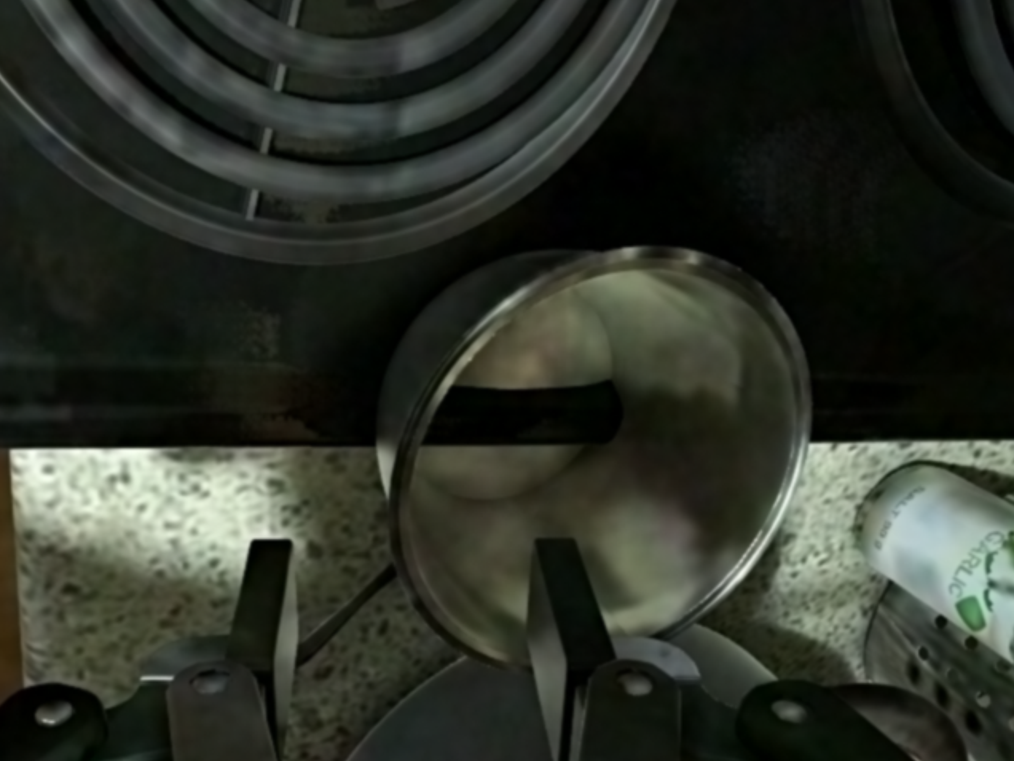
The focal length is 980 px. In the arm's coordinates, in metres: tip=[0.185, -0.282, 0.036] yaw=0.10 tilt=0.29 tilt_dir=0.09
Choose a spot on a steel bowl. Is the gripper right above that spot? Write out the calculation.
Steel bowl: at (464, 548)
Where the gripper would land: (307, 413)
Offset right in the picture ≈ 0.040 m
Offset up in the picture ≈ -0.039 m
Picture right, in the arm's axes = (cos(yaw), sin(yaw)) = (cos(0.10), sin(0.10)) = (0.995, 0.100)
Picture up, in the arm's axes = (-sin(yaw), cos(yaw)) = (-0.100, 0.995)
Move = offset right × picture right + offset up × picture up = 0.040 × (0.995, 0.100) + (-0.039) × (-0.100, 0.995) = (0.044, -0.035) m
Target = tip + move = (0.185, -0.282) + (0.044, -0.035) = (0.229, -0.317) m
Length of the move = √(0.044² + (-0.035)²) = 0.056 m
Lined up (within 0.02 m)? 0.056 ≥ 0.02, so no
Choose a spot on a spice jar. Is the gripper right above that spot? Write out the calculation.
Spice jar: at (1005, 586)
Where the gripper would land: (307, 413)
Offset right in the picture ≈ 0.235 m
Offset up in the picture ≈ -0.083 m
Picture right, in the arm's axes = (cos(yaw), sin(yaw)) = (cos(0.10), sin(0.10)) = (0.995, 0.100)
Picture up, in the arm's axes = (-sin(yaw), cos(yaw)) = (-0.100, 0.995)
Move = offset right × picture right + offset up × picture up = 0.235 × (0.995, 0.100) + (-0.083) × (-0.100, 0.995) = (0.242, -0.059) m
Target = tip + move = (0.185, -0.282) + (0.242, -0.059) = (0.427, -0.341) m
Length of the move = √(0.242² + (-0.059)²) = 0.249 m
Lined up (within 0.02 m)? 0.249 ≥ 0.02, so no
